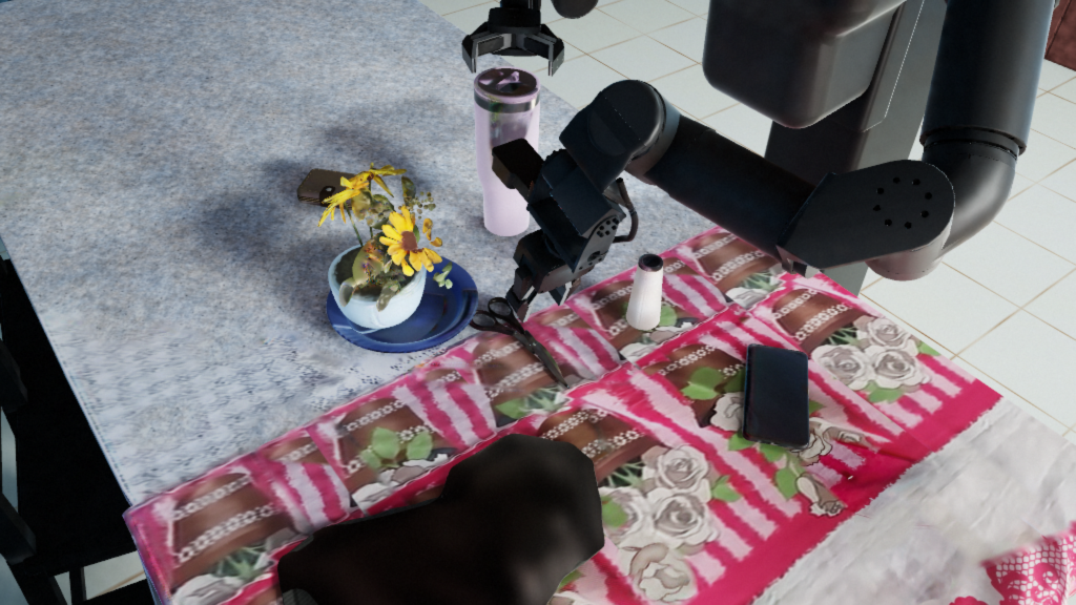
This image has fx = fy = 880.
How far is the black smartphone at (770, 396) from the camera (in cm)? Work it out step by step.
Actual span ≈ 7.9 cm
Opposite edges: (744, 395), (808, 398)
Span in pixels = √((808 − 744)² + (398 − 395)²) = 64 px
Distance = focal length × actual span / span in pixels = 880 × 7.9 / 64 = 108.6 cm
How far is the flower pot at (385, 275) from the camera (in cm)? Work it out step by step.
Actual span ≈ 19.2 cm
Opposite edges: (352, 178), (403, 321)
Span in pixels = √((403 − 352)² + (321 − 178)²) = 152 px
Distance = focal length × actual span / span in pixels = 880 × 19.2 / 152 = 111.2 cm
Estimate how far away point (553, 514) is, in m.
0.946
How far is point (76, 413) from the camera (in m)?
1.397
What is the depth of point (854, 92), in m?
1.078
